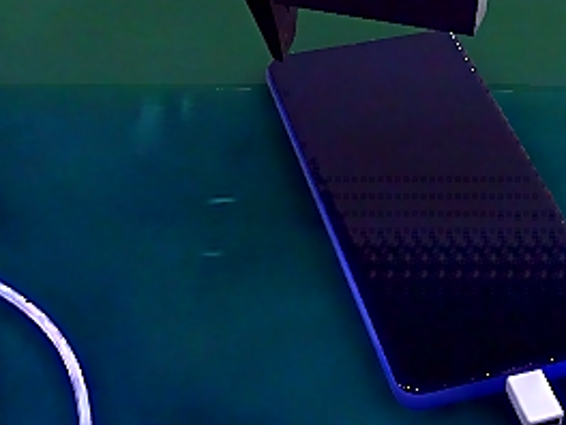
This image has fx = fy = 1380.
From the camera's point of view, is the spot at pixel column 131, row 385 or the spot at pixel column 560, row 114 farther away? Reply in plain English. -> The spot at pixel column 560, row 114 sits farther back.
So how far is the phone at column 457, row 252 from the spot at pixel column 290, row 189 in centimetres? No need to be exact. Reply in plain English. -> The distance is about 7 centimeters.
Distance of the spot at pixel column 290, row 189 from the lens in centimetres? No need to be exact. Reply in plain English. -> Its depth is about 46 centimeters.
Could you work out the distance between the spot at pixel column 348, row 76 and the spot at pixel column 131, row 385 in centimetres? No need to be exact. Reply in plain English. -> Around 15 centimeters, point to point.
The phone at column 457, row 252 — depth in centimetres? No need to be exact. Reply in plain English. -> I'd estimate 43 centimeters.
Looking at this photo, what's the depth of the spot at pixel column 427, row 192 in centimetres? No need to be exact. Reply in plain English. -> It's about 45 centimeters away.
